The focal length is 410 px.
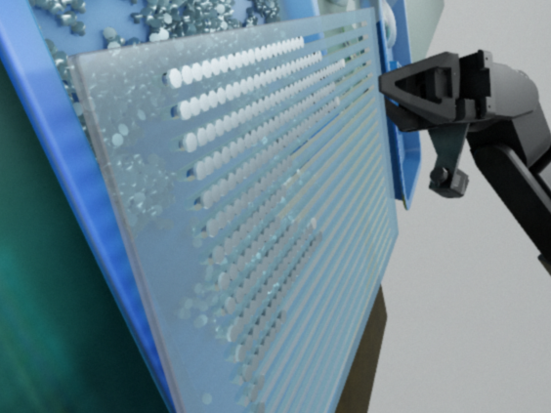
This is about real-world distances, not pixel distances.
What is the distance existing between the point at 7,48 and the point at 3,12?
1.0 centimetres

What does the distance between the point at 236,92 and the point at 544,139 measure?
1.475 ft

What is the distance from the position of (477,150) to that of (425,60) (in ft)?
0.488

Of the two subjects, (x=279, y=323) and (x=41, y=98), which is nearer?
(x=41, y=98)

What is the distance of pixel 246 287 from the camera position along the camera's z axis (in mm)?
169

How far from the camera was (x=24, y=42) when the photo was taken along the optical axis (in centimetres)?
11.5

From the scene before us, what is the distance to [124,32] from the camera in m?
0.190

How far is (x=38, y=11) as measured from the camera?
148 mm

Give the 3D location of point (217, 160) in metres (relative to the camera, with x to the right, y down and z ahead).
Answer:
(-0.022, -0.017, 0.148)

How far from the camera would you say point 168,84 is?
124mm

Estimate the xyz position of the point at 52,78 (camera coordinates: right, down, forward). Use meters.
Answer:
(-0.073, -0.041, 0.124)

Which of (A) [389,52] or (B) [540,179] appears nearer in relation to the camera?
(B) [540,179]

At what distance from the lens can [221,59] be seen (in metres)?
0.148

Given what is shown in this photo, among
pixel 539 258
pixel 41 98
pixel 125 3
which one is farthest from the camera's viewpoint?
pixel 539 258

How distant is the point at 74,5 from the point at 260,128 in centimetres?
9.5

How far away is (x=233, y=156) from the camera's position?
15.8cm

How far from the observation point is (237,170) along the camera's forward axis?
16.1 centimetres
